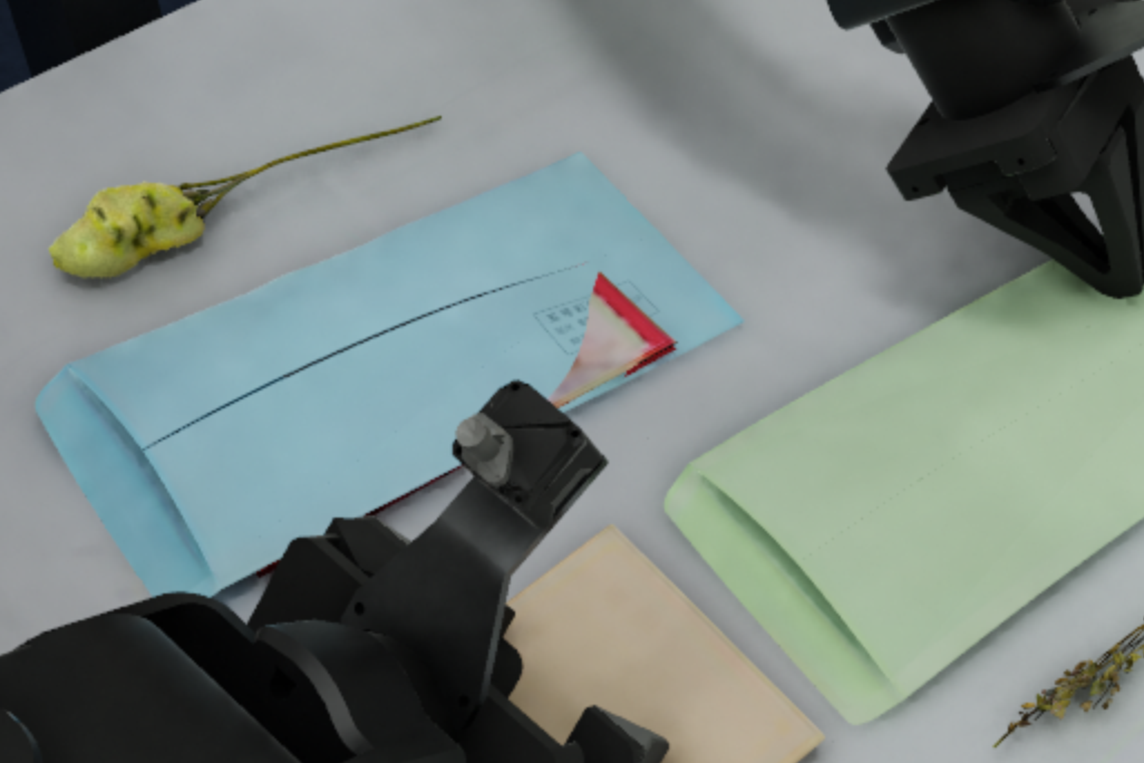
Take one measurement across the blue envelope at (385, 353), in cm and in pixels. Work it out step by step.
Actual span ≈ 23.0 cm
Opposite edges: (91, 505), (646, 219)
Apparent span = √((646 − 91)² + (505 − 219)²) = 624 px
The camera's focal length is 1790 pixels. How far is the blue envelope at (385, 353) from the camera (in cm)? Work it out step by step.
Distance from the camera = focal length × actual span ÷ apparent span = 1790 × 23.0 ÷ 624 = 66.0 cm
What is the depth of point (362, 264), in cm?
65.3
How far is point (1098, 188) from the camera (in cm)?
63.0
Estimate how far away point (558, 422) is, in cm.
43.7
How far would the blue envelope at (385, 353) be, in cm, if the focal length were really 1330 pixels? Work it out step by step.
Distance from the camera = focal length × actual span ÷ apparent span = 1330 × 23.0 ÷ 624 = 49.0 cm
